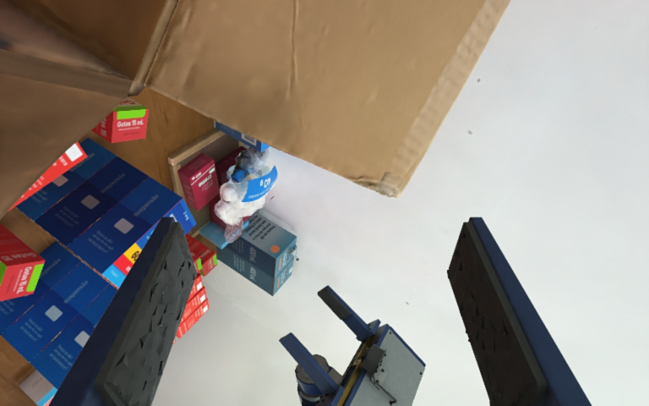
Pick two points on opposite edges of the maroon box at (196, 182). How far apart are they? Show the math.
Actual size ≈ 5.9 cm
Opposite edges: (182, 187), (217, 176)
Apparent size = √((217 − 182)² + (187 − 176)²) = 37 px
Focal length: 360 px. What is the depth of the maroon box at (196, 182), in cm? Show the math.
Depth = focal length × actual size / apparent size = 360 × 5.9 / 37 = 57.4 cm
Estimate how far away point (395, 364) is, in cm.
49.8
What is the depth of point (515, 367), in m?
0.082
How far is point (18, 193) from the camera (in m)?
0.138
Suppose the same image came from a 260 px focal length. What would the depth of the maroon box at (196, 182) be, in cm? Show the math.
Depth = focal length × actual size / apparent size = 260 × 5.9 / 37 = 41.5 cm
